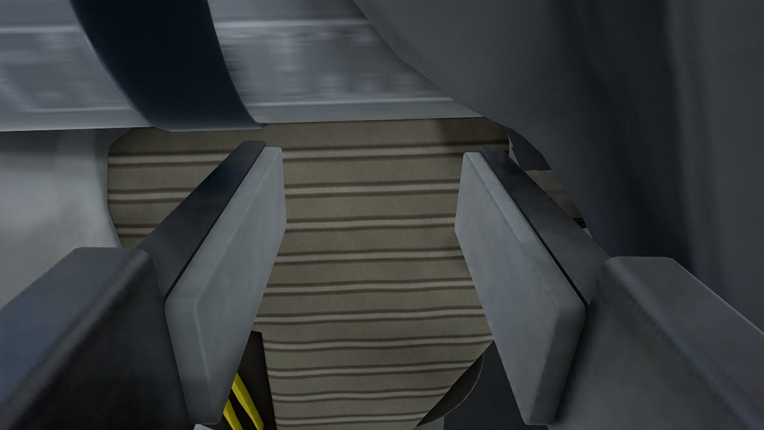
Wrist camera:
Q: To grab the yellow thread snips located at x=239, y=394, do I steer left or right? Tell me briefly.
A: The yellow thread snips located at x=239, y=394? left.
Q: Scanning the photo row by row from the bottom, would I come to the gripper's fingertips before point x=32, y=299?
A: No.
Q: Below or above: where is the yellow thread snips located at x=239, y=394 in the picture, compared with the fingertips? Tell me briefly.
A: In the picture, the yellow thread snips located at x=239, y=394 is below the fingertips.
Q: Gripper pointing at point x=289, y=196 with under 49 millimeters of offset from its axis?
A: no
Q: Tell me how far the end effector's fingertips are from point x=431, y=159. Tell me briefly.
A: Something like 199 millimeters.
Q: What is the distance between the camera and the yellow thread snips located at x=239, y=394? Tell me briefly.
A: Close to 343 millimeters.
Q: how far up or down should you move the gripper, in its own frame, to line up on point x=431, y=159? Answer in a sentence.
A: Move 61 millimeters down.
